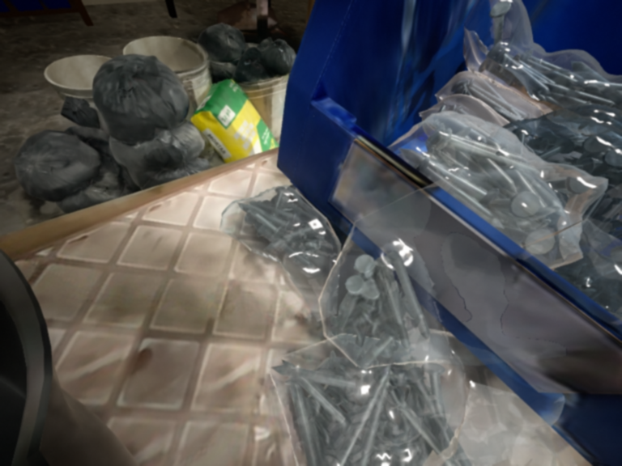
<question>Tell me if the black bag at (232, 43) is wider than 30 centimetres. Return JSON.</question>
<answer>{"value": false}</answer>
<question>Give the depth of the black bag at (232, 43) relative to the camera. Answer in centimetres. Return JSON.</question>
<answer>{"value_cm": 115.0}</answer>
